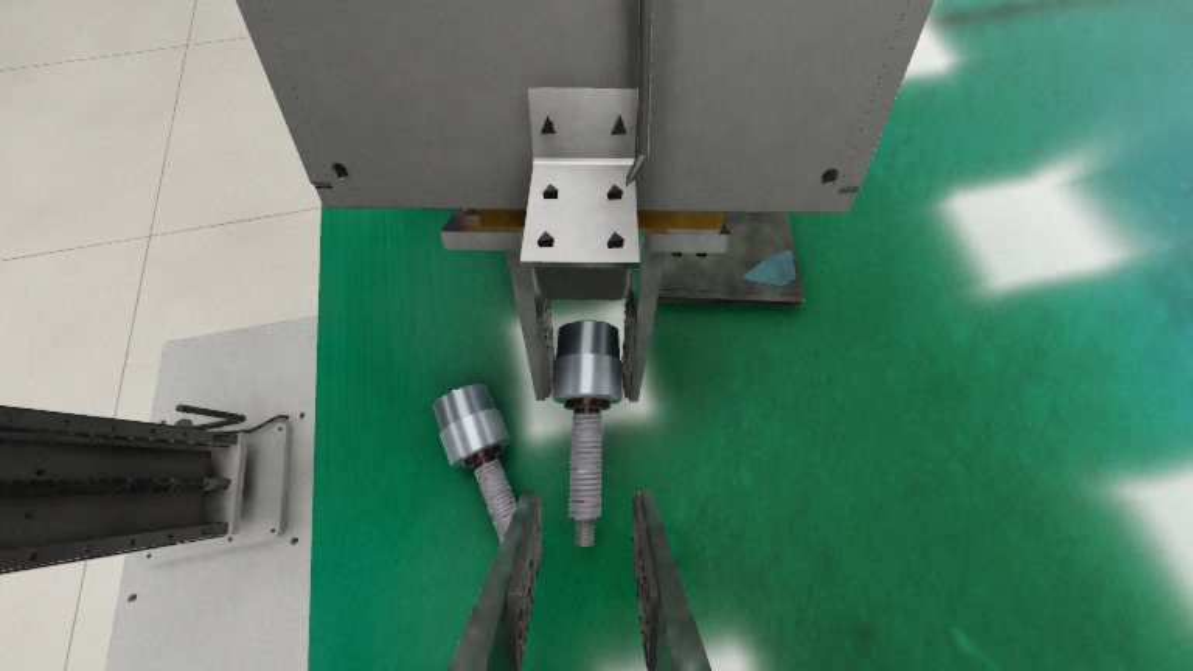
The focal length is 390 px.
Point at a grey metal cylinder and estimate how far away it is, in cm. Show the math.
Position in the image: (468, 443)
Opposite edges: (455, 389), (484, 462)
Size in pixels = √((484 − 455)² + (462 − 389)²) = 79 px
Physical size ≈ 4.0 cm
Depth = focal length × physical size ÷ size in pixels = 390 × 4.0 ÷ 79 = 19.7 cm
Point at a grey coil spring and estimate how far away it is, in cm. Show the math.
Position in the image: (584, 435)
Opposite edges: (584, 518), (586, 413)
Size in pixels = √((586 − 584)² + (518 − 413)²) = 105 px
Physical size ≈ 4.2 cm
Depth = focal length × physical size ÷ size in pixels = 390 × 4.2 ÷ 105 = 15.6 cm
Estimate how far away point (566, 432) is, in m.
0.226
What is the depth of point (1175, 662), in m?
0.190
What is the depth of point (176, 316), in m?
1.048
